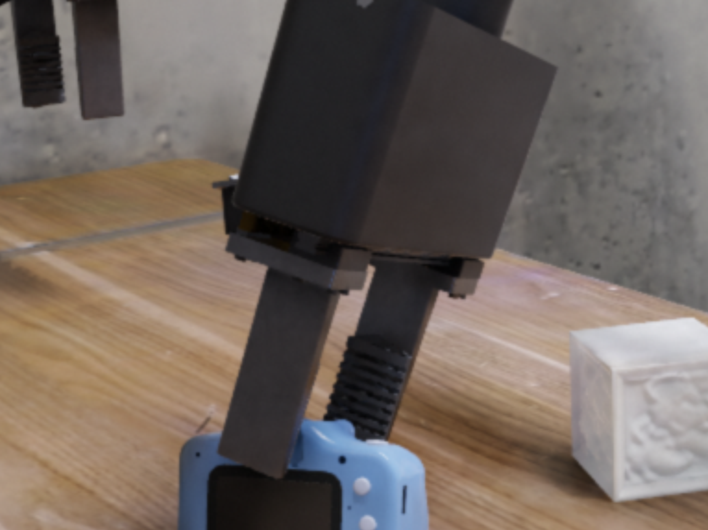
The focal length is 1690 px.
Tell me how far into the scene the white cube at (x=636, y=429) sits, measured from the camera.
=> 61.9 centimeters.
Quick one: depth of the spot at pixel (x=182, y=154)?
=> 137.6 centimeters.
Quick one: depth of the spot at pixel (x=15, y=479)?
=> 68.6 centimeters.
Tell me how far into the scene the spot at pixel (x=374, y=329) sits, measured from the camera.
=> 60.3 centimeters.
Assess if the spot at pixel (x=244, y=455) is at a larger distance from the camera than the spot at pixel (x=204, y=87).
=> No.
Looking at this photo, is the spot at pixel (x=342, y=28) farther from the camera than the spot at pixel (x=681, y=229)?
=> No.
Give an estimate of the distance between the white cube at (x=636, y=429) and the spot at pixel (x=342, y=28).
=> 21.3 centimeters.
distance the spot at pixel (x=182, y=154) and the spot at pixel (x=244, y=455)
=> 86.5 centimeters.
